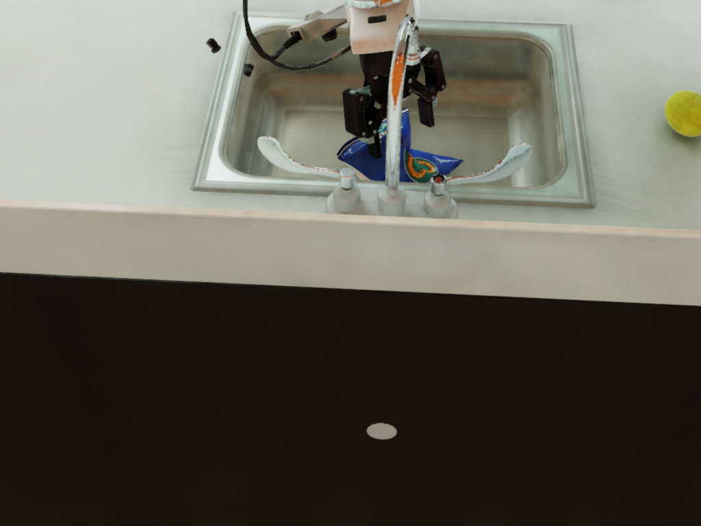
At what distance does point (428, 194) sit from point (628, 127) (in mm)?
313

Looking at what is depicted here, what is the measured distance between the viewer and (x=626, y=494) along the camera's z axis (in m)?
1.381

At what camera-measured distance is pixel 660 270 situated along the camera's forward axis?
40.47 inches

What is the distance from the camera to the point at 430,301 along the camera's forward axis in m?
1.088

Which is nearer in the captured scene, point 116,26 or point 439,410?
point 439,410

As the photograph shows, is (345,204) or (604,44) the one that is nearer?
(345,204)

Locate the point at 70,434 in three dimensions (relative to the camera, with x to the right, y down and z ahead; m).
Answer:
(-0.383, 0.235, 1.355)

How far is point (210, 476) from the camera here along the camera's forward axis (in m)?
1.419

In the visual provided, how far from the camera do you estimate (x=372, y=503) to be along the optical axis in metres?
1.450

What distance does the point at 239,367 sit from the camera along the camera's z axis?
1.208 metres

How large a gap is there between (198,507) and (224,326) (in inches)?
18.32

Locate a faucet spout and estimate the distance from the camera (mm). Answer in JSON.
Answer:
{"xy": [405, 35], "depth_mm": 986}

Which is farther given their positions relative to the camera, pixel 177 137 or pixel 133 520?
pixel 133 520

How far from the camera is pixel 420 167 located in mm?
1284

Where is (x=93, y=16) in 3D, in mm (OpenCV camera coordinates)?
(-367, -351, 1412)

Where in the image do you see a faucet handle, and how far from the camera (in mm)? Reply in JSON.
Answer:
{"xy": [511, 164], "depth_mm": 1090}

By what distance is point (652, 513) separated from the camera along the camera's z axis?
55.80 inches

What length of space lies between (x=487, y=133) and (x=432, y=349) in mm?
398

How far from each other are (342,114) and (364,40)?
1.096 feet
